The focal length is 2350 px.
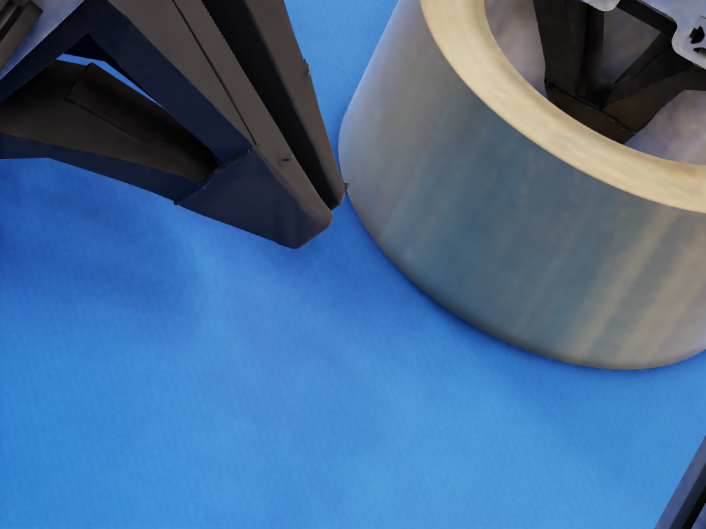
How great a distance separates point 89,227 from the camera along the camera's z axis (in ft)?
1.69

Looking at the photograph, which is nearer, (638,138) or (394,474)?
(394,474)

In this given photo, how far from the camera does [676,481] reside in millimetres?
527

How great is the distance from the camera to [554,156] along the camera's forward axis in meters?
0.51

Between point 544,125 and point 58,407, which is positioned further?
point 544,125

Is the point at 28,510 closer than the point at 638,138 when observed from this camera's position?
Yes

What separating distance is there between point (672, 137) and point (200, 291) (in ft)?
0.47

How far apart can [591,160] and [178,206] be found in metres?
0.10

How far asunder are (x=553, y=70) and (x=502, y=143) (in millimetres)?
63

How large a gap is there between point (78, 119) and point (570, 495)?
0.444 feet

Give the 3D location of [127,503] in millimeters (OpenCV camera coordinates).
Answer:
(-44, 47, 464)

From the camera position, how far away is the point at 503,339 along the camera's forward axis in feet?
1.77

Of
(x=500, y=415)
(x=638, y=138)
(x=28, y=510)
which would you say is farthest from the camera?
(x=638, y=138)

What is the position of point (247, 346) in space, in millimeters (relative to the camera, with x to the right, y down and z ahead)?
(-23, 18, 508)

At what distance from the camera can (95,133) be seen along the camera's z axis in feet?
1.55

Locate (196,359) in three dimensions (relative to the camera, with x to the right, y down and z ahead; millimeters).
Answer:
(-33, 20, 499)

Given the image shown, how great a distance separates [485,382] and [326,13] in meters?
0.12

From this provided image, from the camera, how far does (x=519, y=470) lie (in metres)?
0.51

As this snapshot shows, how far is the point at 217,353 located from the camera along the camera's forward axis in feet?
1.65

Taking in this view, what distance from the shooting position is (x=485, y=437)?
0.52 m

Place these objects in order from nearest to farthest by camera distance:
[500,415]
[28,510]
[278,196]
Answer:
[28,510]
[278,196]
[500,415]

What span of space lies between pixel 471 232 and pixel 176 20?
0.335 feet

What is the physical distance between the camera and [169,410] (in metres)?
0.49
